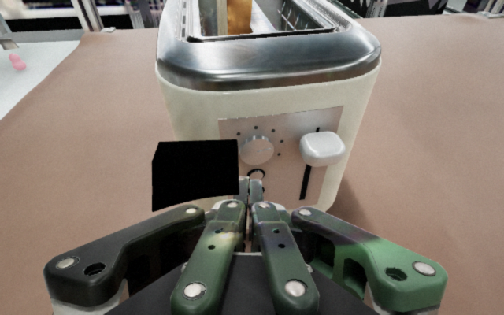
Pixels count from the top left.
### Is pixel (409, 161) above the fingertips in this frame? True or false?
true

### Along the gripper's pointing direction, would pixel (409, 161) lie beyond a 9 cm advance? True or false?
true

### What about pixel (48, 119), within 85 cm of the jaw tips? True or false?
true

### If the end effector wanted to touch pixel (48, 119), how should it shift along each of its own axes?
32.8 cm left; 1.6 cm up; 26.5 cm forward

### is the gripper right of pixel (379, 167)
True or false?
false

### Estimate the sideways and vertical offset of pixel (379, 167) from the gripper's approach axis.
16.5 cm right; 3.3 cm down

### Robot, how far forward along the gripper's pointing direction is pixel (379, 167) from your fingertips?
approximately 16.3 cm

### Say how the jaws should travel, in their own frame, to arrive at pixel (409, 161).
20.8 cm right; 2.7 cm down; 17.2 cm forward

